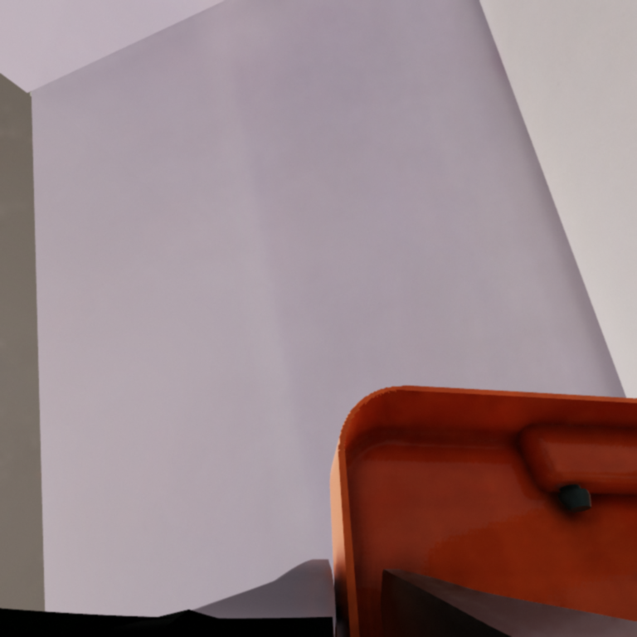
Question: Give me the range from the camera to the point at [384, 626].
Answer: Approx. 78 mm.

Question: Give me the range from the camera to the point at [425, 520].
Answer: Approx. 101 mm.

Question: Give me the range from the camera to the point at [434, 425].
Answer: Approx. 117 mm.

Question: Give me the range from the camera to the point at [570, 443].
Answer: Approx. 114 mm.

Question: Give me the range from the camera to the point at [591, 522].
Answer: Approx. 106 mm.

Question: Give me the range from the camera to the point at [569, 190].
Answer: Approx. 427 mm.

